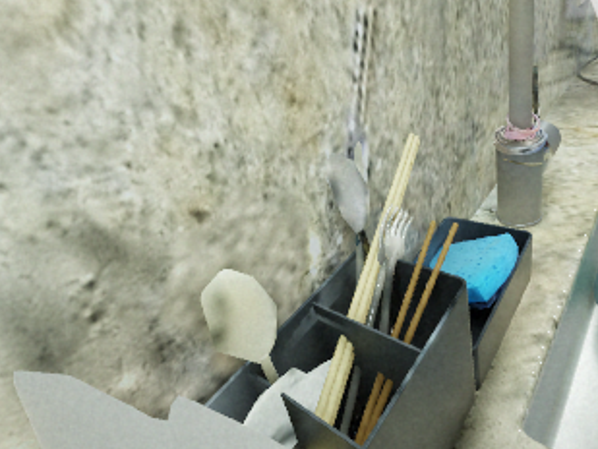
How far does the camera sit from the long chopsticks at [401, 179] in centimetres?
Estimated at 29.0 cm.
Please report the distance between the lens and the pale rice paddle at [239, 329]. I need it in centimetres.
Depth: 21.2 cm.
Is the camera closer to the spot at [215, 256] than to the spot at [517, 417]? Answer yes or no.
Yes.
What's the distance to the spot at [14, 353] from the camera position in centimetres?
Maybe 15.7 cm.
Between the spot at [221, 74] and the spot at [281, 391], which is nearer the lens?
The spot at [221, 74], by the look of it.
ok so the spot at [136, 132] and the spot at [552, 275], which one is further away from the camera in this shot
Farther: the spot at [552, 275]
